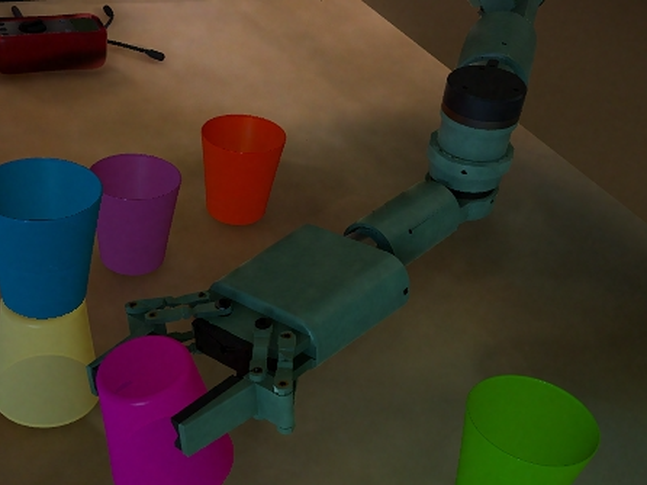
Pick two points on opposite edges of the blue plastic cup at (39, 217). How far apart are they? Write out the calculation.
Actual span: about 10.5 cm
Edge pixels: (39, 158), (39, 319)
Apparent span = 319 - 158 = 161 px
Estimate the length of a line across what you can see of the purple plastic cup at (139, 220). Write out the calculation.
Actual span: about 10.4 cm
Edge pixels: (132, 154), (146, 272)
Apparent span = sqrt((146 - 132)^2 + (272 - 154)^2) = 119 px
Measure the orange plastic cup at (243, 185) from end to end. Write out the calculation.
Actual span: about 10.5 cm
Edge pixels: (243, 115), (243, 225)
Apparent span = 225 - 115 = 110 px
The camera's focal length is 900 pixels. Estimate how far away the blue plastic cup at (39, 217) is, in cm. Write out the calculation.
Depth = focal length * actual span / apparent span = 900 * 10.5 / 161 = 58.7 cm
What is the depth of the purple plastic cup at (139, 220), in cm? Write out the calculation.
Depth = focal length * actual span / apparent span = 900 * 10.4 / 119 = 78.7 cm
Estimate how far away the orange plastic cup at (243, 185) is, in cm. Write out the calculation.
Depth = focal length * actual span / apparent span = 900 * 10.5 / 110 = 85.9 cm
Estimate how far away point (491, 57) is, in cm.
74.5
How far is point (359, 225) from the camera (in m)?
0.635
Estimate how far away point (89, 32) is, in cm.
108.5
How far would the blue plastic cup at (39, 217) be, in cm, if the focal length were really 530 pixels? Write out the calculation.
Depth = focal length * actual span / apparent span = 530 * 10.5 / 161 = 34.6 cm
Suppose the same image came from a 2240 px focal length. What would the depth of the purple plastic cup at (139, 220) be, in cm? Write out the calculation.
Depth = focal length * actual span / apparent span = 2240 * 10.4 / 119 = 195.8 cm
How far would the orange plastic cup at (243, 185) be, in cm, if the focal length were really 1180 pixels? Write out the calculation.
Depth = focal length * actual span / apparent span = 1180 * 10.5 / 110 = 112.6 cm
